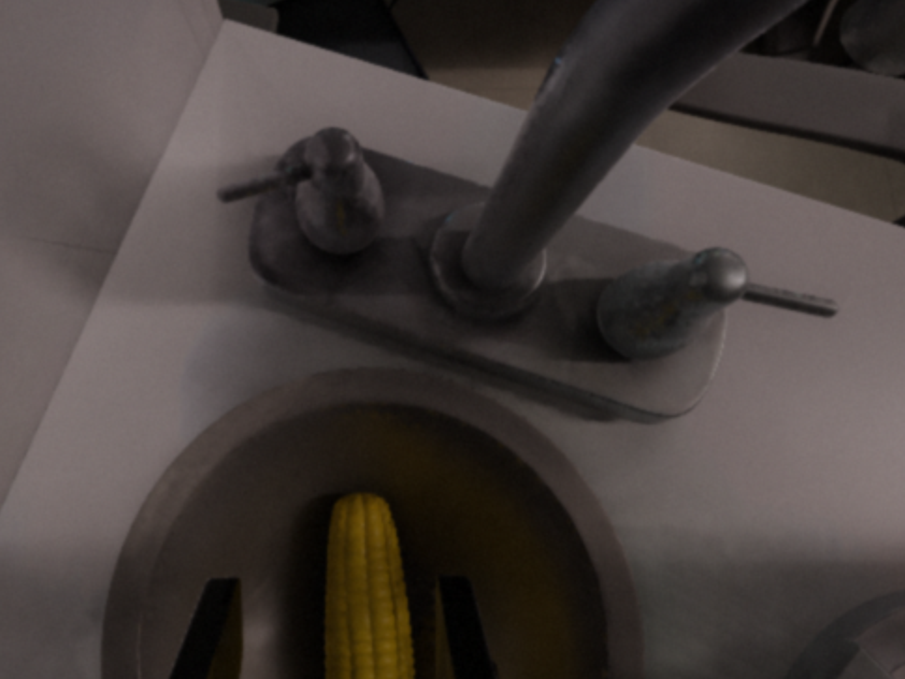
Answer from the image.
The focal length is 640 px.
**Question:** How far is the tap knob seen at <326, 210> beyond where the jaws currently end, along the gripper axis?
**Answer:** 71 millimeters

**Question:** Is the target, the surface at <156, 4>, left or right of where the fingers are?
**Answer:** Left

**Question:** Operator check: the surface at <546, 274> left or right of TCP?
**Answer:** Right

**Question:** how much further forward from the jaw tips to the surface at <546, 274>
**Answer:** 93 millimeters

**Question:** Along the approach vector, what's the offset from the TCP to the surface at <262, 535>?
**Answer:** 106 millimeters

**Question:** How big a vertical shift, in the gripper frame, aims the gripper at the surface at <546, 274>?
**Answer:** Up: 53 millimeters

**Question:** Estimate how much forward motion is left before the fingertips draw even with the surface at <156, 4>.
**Answer:** 105 millimeters

